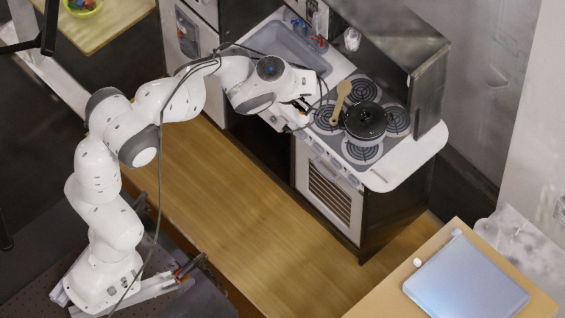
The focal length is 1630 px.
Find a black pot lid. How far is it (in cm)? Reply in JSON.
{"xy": [360, 115], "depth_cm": 454.1}
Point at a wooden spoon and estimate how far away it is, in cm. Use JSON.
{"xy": [342, 90], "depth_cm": 466.2}
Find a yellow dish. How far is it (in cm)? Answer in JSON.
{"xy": [84, 15], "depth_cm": 498.3}
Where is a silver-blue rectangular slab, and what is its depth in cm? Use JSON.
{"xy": [455, 267], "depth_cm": 380.0}
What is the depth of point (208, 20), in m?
4.682
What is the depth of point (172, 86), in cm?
391.3
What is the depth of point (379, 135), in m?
4.531
